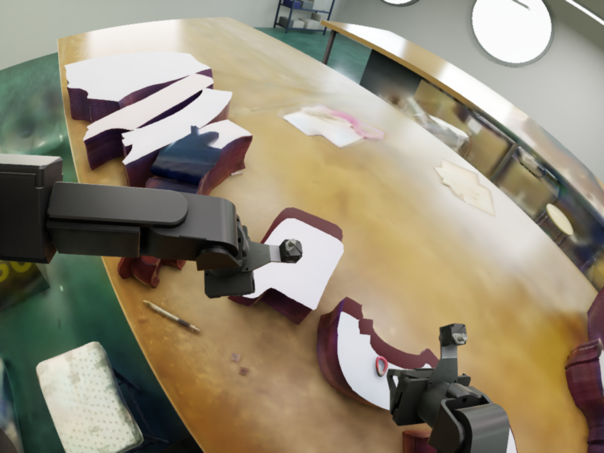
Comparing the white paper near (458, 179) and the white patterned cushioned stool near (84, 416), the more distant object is the white paper.
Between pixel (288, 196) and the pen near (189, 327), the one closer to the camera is the pen near (189, 327).
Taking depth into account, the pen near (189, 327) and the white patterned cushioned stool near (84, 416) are 16.0 in apart.
